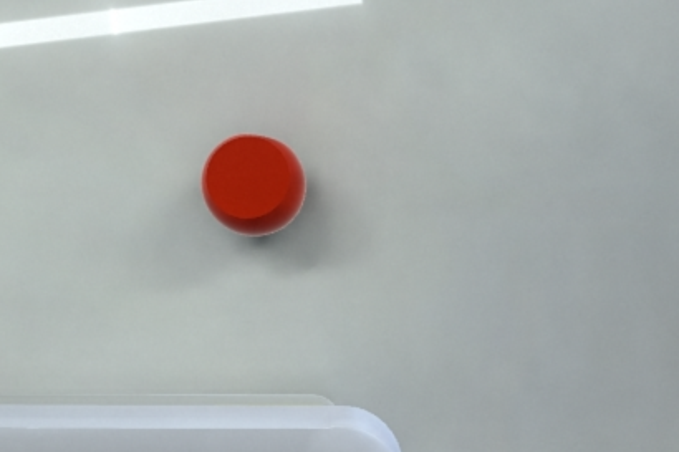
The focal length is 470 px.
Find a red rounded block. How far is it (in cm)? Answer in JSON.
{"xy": [267, 181], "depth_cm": 23.8}
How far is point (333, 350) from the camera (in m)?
0.27
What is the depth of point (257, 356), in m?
0.27
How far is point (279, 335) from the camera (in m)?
0.27
